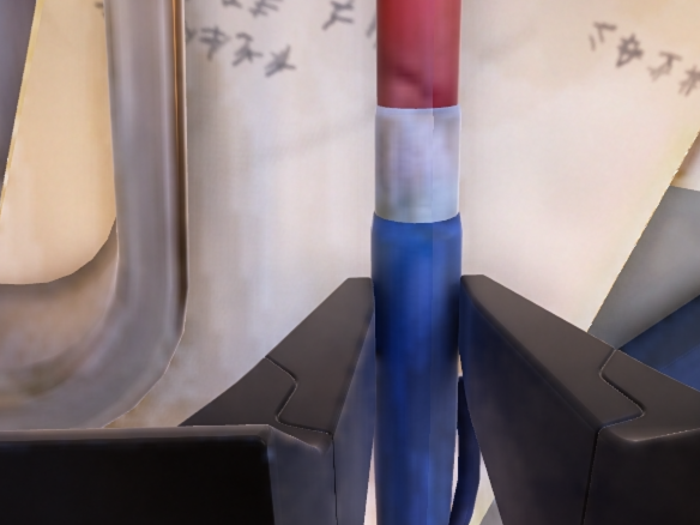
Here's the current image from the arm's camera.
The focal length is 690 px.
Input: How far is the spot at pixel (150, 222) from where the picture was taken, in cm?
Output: 11.2 cm
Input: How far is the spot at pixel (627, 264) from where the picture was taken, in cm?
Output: 15.6 cm
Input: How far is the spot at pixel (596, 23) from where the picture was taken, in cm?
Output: 13.2 cm
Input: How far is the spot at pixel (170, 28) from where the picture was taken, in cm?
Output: 10.2 cm
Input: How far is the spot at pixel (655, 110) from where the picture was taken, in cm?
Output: 13.8 cm
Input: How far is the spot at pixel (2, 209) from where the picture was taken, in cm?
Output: 14.5 cm
